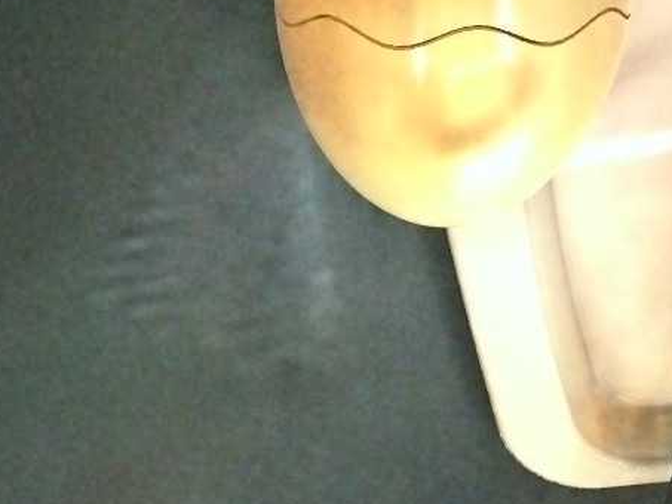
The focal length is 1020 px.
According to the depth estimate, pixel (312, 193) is 17.7 centimetres from the camera.
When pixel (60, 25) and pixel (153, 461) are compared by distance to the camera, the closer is pixel (60, 25).
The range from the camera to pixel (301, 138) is 17.2 centimetres.
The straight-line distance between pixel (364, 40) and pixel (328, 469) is 11.6 centimetres.
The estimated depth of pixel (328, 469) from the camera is 20.5 centimetres.
